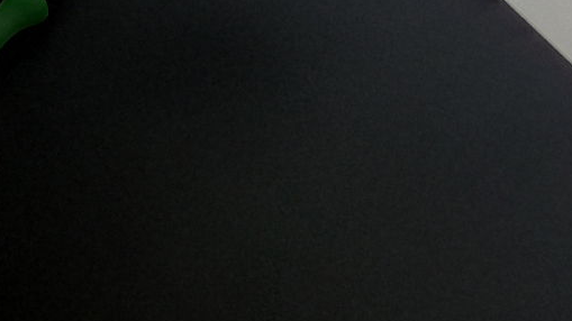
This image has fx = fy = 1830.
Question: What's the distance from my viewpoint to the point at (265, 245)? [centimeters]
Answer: 95.2 centimeters

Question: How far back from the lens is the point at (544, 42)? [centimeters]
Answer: 103.6 centimeters

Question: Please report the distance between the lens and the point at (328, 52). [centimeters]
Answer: 100.9 centimeters

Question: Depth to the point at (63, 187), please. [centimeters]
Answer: 94.6 centimeters

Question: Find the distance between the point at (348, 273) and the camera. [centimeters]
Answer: 95.3 centimeters

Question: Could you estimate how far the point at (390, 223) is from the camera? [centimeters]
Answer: 97.0 centimeters

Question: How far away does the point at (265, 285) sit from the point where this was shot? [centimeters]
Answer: 94.2 centimeters

